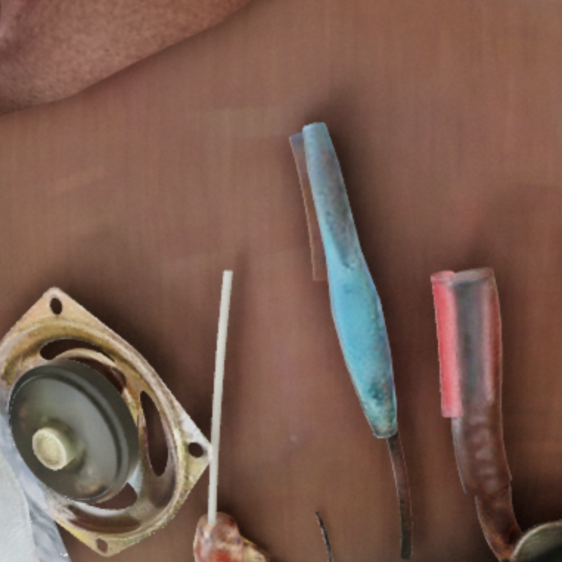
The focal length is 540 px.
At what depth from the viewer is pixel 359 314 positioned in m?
0.139

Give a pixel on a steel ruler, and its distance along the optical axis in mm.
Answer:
(543, 537), 135 mm

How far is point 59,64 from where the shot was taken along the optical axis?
0.486ft

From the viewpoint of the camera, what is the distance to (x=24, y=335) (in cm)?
16.9

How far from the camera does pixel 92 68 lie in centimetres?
15.3

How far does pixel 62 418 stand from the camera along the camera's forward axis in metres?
0.154

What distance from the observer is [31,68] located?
148 mm

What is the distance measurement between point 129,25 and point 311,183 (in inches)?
2.83

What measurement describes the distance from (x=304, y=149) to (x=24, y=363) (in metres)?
0.119

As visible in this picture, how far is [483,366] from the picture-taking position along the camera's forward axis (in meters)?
0.131

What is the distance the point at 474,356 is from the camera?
0.131m

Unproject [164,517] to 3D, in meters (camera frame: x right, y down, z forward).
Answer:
(-0.040, 0.076, 0.163)

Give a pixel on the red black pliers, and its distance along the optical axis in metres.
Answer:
(480, 406), 0.133 metres

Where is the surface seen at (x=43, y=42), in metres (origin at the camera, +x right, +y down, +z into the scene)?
(-0.073, -0.071, 0.141)
